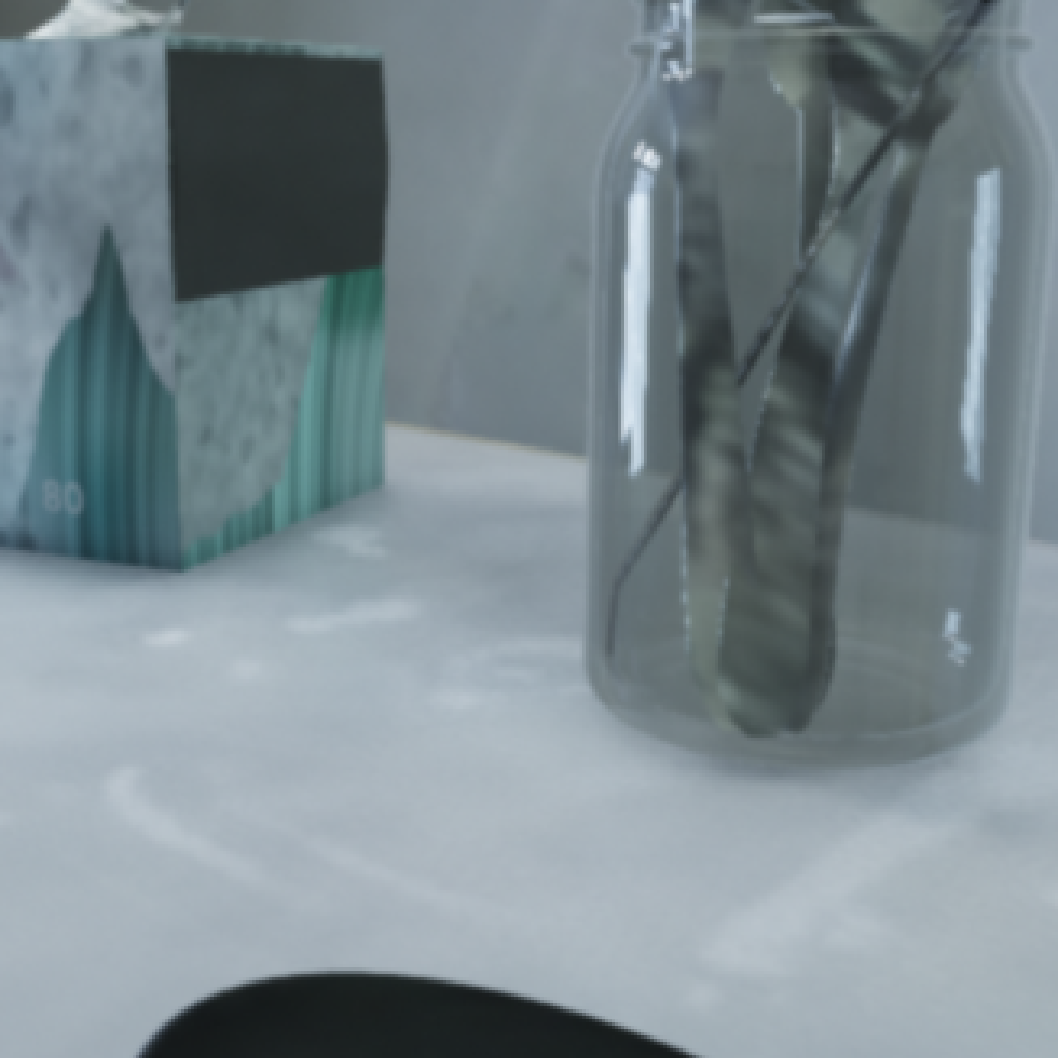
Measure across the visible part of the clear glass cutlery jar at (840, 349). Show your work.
Real size ≈ 7.5 cm
Edge pixels: (589, 337), (1041, 359)
Apparent size = √((1041 − 589)² + (359 − 337)²) = 453 px
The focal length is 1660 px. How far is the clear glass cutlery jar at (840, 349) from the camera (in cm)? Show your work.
Depth = focal length × real size / apparent size = 1660 × 7.5 / 453 = 27.5 cm
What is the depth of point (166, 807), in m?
0.273
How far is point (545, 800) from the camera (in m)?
0.275
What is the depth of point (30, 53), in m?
0.400
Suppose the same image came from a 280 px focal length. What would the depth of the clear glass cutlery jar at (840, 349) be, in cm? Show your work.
Depth = focal length × real size / apparent size = 280 × 7.5 / 453 = 4.6 cm
